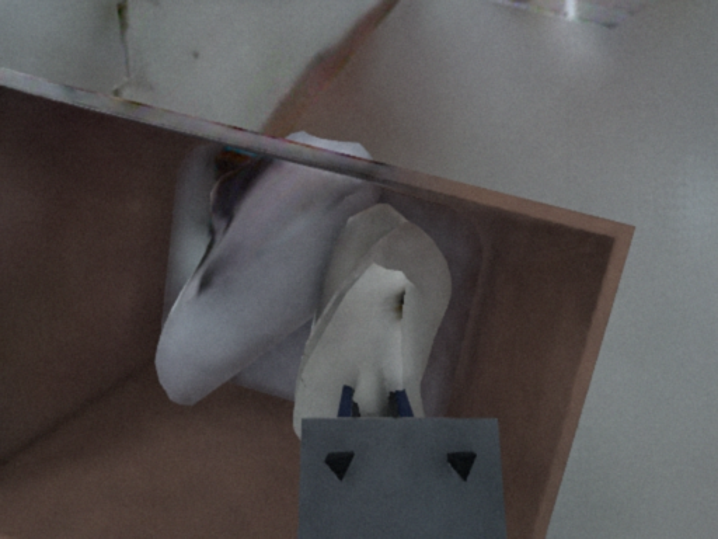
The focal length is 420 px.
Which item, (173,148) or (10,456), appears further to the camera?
(173,148)

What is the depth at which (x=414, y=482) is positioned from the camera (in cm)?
5.6

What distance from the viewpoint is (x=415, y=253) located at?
201 millimetres

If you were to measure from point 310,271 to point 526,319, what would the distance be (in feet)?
0.413

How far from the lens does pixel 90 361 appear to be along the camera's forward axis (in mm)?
288

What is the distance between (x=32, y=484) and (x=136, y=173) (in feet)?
0.650

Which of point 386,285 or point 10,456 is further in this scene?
point 10,456

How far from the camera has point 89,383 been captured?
0.954 ft

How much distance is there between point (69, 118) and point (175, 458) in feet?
0.681

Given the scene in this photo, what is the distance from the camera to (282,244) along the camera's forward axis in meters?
0.253

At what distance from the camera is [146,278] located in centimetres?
33.9

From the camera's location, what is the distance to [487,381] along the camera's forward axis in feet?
0.896

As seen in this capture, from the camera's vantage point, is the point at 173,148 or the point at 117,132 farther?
the point at 173,148

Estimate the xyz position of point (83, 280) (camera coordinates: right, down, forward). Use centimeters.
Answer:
(-17.4, 0.7, 26.7)

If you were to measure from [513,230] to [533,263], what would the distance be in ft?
0.168

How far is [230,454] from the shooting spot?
28.0 cm

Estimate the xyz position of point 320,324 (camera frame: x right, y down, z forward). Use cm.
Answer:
(-1.7, 2.4, 18.6)

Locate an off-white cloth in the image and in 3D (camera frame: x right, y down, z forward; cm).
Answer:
(386, 303), at (1.0, 1.3, 15.6)
